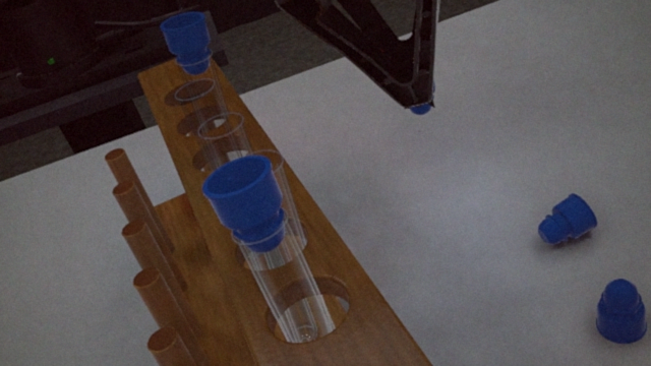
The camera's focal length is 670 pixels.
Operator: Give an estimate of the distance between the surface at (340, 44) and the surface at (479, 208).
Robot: 0.100 metres.
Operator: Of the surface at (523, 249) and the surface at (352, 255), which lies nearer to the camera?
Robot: The surface at (352, 255).
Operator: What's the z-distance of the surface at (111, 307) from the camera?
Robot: 0.316 metres.
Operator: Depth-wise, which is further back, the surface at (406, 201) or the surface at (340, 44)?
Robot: The surface at (406, 201).
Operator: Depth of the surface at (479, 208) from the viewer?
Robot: 0.305 metres.
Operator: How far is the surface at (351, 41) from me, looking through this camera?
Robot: 0.264 metres.
